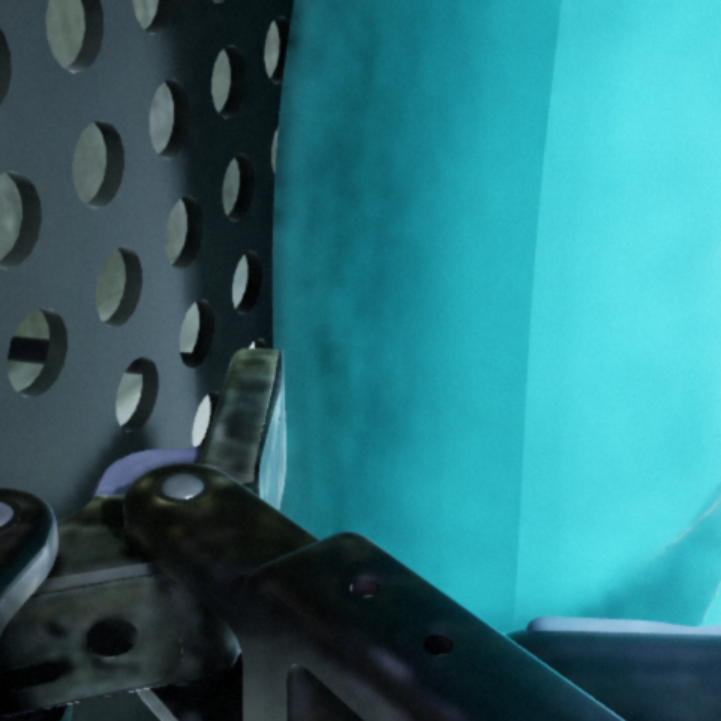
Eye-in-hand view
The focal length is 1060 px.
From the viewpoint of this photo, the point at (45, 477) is 167 mm away.
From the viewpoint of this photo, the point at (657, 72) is 122 mm away.
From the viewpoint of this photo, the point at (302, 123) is 167 mm away.
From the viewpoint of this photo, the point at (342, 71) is 148 mm away.
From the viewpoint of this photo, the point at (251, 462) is 120 mm away.
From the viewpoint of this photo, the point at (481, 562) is 163 mm away.
